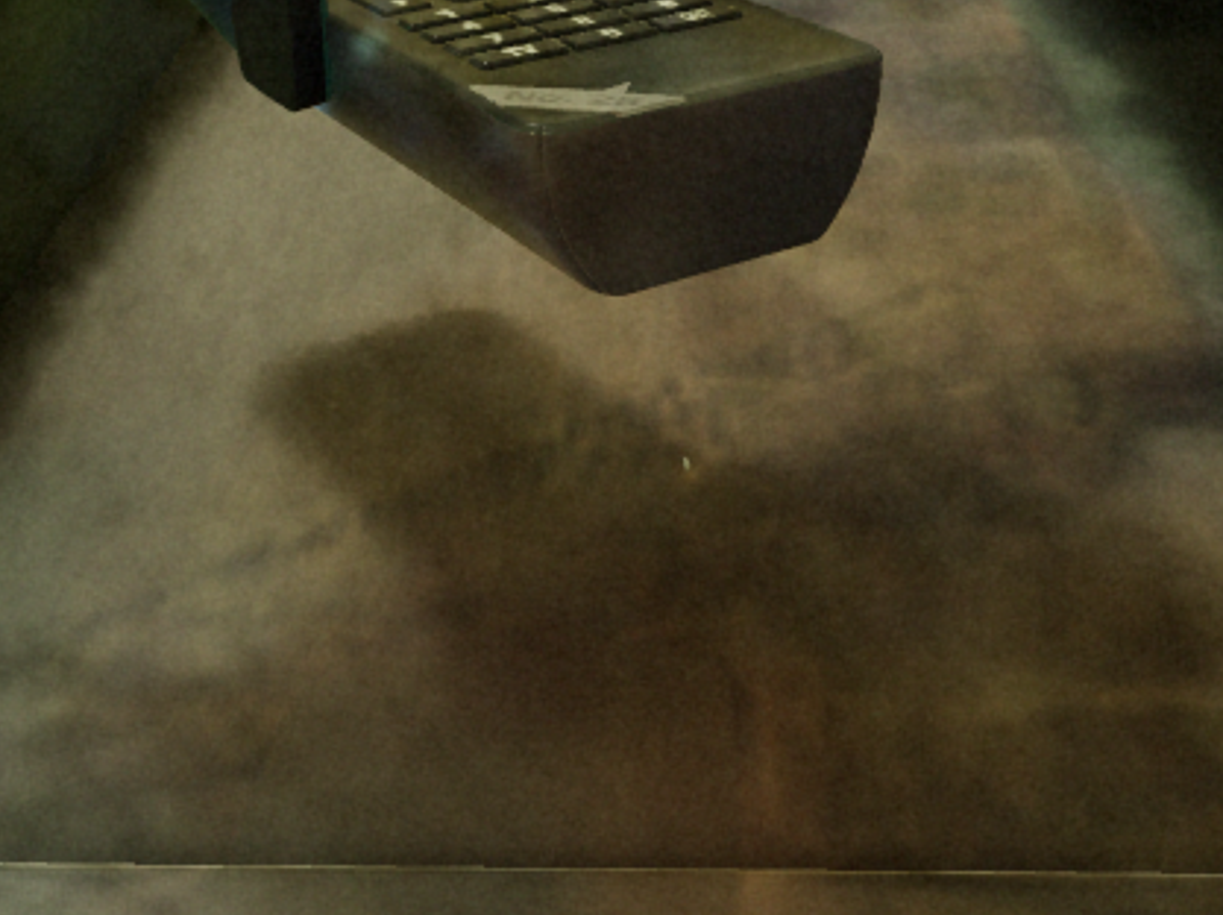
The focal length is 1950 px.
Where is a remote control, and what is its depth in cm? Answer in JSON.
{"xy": [582, 145], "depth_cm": 23.5}
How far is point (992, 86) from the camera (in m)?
0.474
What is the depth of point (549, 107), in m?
0.239
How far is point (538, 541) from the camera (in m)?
0.310
